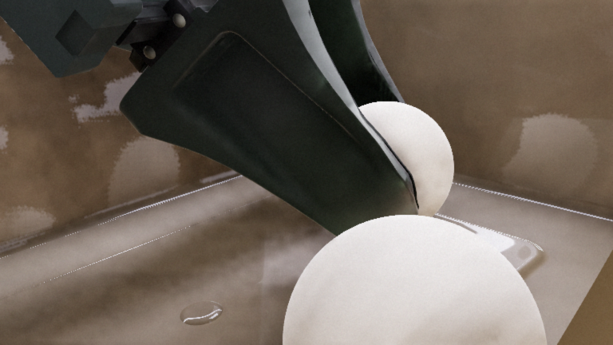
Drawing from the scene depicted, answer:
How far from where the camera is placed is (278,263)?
148 mm

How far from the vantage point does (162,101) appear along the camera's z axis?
0.393 feet

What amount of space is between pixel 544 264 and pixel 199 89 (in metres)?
0.104

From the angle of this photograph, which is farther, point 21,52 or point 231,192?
point 231,192

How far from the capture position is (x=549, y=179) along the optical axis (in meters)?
0.178

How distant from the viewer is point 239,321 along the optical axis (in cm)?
12.3

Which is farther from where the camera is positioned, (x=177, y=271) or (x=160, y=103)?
(x=177, y=271)

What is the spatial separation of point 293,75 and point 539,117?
0.106 m

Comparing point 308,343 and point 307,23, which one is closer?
point 308,343

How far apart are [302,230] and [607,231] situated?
0.306 feet

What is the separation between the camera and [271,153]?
0.134 m

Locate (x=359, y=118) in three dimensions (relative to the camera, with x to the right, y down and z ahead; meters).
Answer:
(0.013, -0.013, 0.124)

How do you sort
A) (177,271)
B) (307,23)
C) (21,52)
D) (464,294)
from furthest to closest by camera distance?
1. (21,52)
2. (177,271)
3. (307,23)
4. (464,294)

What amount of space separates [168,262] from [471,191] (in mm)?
112

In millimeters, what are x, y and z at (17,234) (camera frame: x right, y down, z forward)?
(-97, 21, 173)

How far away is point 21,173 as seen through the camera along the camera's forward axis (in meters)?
0.174

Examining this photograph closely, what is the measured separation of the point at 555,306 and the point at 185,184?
0.475 ft

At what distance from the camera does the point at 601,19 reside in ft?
0.536

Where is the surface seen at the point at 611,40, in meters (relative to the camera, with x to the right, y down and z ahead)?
(0.096, -0.042, 0.162)

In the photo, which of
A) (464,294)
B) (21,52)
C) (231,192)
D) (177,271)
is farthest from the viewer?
(231,192)

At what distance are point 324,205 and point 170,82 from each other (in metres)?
0.050

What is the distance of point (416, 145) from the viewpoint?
0.453 ft

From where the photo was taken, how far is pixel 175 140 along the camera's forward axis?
12.7 centimetres
